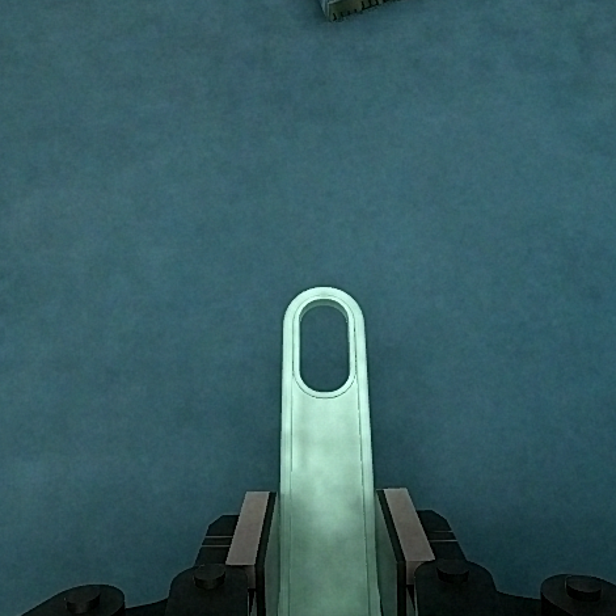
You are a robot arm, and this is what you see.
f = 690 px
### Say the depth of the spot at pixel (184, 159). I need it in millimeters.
Around 265mm.

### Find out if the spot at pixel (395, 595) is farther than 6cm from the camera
Yes.

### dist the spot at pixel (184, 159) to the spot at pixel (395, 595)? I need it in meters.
Around 0.190m.

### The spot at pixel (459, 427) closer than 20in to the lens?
Yes.

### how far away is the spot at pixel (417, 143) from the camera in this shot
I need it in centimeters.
Around 26.7cm.

